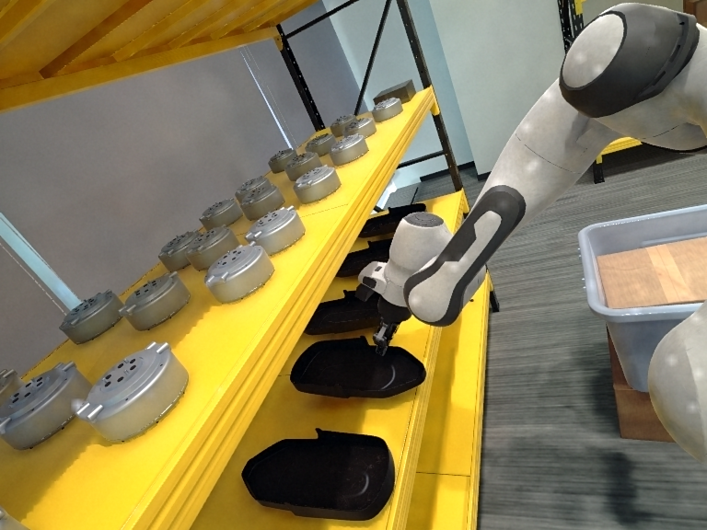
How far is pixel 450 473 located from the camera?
109.1 cm

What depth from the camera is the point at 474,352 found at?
4.654 feet

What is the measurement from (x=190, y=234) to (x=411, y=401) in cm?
56.3

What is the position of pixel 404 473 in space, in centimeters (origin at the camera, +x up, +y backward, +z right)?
(-36.2, -69.8, 8.9)

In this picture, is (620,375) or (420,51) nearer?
(620,375)

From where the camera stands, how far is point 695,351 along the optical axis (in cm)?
26.4

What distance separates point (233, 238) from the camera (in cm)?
73.6

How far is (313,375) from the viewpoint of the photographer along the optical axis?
37.59 inches

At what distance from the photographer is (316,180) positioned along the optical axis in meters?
0.78

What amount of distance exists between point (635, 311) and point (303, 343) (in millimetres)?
828

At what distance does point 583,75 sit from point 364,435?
0.64 metres

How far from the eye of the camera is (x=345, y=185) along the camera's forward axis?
81.3 centimetres

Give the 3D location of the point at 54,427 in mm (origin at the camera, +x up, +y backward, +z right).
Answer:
(-180, -444, -331)

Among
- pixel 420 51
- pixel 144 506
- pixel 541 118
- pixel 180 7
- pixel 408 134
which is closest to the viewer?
pixel 144 506

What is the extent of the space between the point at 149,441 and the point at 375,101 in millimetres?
1268

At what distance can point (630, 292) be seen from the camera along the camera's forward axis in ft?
3.53

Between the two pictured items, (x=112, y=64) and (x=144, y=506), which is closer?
(x=144, y=506)
